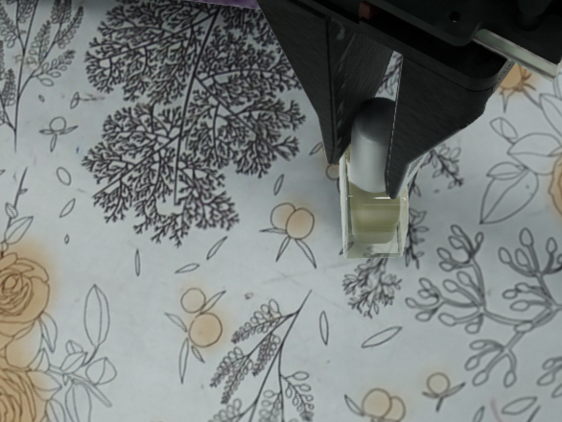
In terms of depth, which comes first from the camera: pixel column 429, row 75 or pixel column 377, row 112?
pixel column 429, row 75
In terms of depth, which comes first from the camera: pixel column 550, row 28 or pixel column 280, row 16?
pixel column 550, row 28
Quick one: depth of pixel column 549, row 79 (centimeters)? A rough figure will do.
22
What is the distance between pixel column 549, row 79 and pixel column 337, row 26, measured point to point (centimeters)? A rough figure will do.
5
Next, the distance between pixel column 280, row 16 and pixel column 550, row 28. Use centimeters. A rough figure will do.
7
